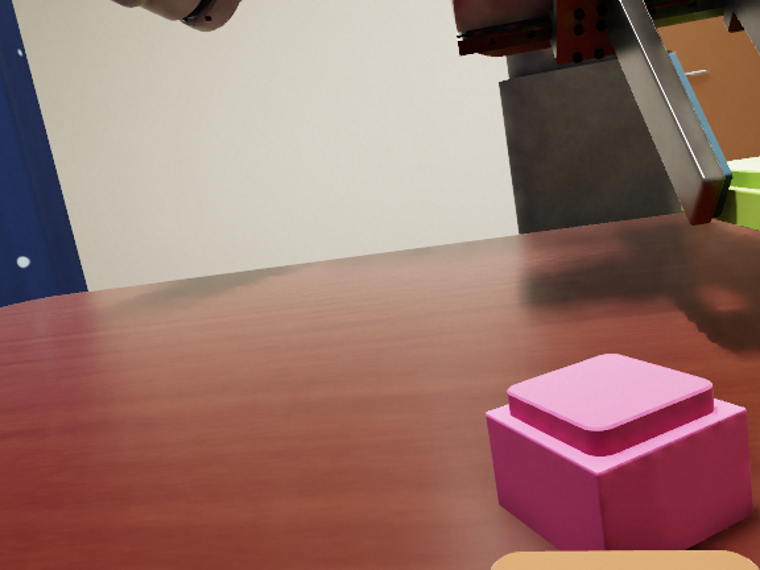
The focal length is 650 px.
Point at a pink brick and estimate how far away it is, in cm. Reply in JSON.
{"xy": [632, 487], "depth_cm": 9.8}
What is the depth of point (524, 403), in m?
0.11
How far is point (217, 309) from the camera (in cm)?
38.4
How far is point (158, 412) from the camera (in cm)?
21.4
